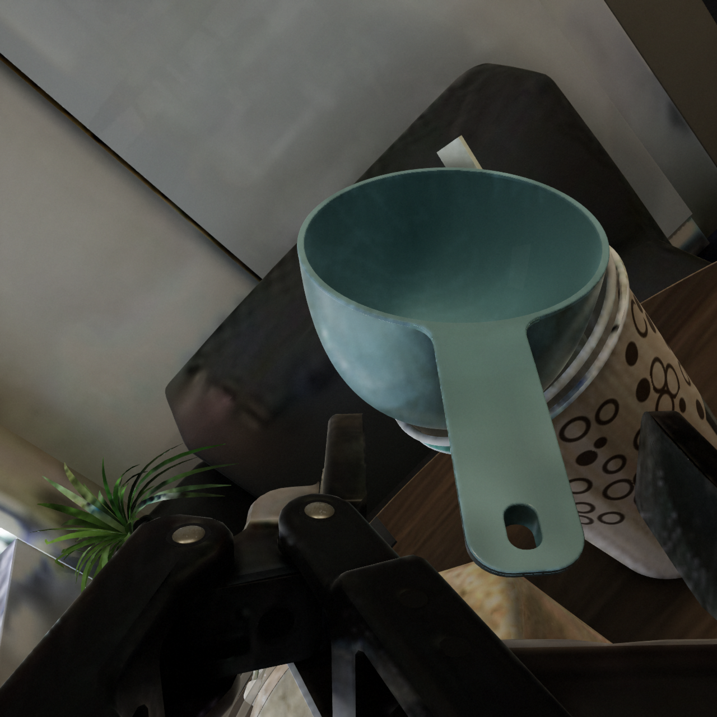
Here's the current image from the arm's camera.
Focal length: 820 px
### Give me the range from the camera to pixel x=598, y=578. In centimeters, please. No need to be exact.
About 32 centimeters from the camera.

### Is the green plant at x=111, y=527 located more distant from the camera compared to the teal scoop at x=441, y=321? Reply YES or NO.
YES.

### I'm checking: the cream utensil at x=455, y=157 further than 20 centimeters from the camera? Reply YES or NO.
YES.

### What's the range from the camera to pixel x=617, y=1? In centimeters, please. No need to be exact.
The camera is 171 centimeters from pixel x=617, y=1.

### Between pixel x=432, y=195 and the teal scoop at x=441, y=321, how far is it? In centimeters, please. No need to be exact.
Looks like 4 centimeters.

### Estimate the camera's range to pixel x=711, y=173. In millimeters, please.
1940 millimeters from the camera.

